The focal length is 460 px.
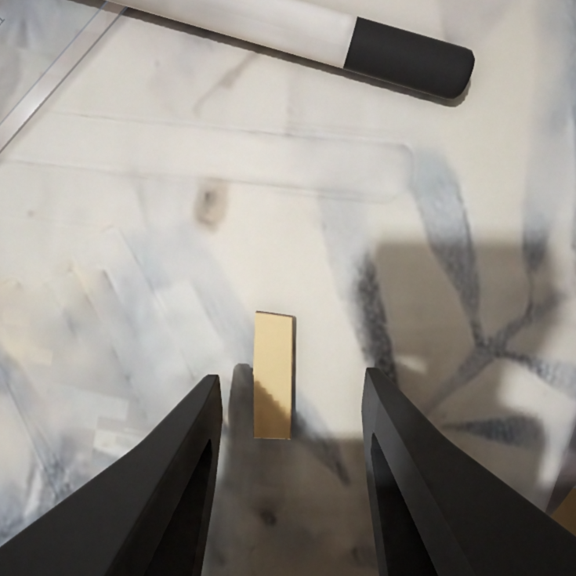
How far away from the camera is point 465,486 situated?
6.3 cm

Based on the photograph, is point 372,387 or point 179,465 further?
point 372,387

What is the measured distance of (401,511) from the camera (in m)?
0.092

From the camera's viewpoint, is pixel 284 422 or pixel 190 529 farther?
pixel 284 422

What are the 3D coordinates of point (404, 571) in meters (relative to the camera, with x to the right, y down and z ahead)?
(0.022, 0.053, 0.086)

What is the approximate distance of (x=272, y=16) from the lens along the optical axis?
0.110m

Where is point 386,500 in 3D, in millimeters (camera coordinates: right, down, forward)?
(20, 43, 94)

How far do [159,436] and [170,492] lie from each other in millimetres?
11

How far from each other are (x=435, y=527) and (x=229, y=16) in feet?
0.373

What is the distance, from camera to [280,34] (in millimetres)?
112

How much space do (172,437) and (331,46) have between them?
3.74 inches

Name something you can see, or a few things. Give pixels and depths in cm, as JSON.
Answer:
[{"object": "tan block", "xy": [273, 350], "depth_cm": 12.3}, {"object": "marker pen", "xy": [242, 18], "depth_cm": 11.1}]

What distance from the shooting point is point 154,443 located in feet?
0.256

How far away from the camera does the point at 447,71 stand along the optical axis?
11.2 centimetres

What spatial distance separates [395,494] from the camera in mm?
94

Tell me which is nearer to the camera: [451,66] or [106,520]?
[106,520]

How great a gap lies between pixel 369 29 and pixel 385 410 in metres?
0.088

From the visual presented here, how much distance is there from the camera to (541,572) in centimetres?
4.8
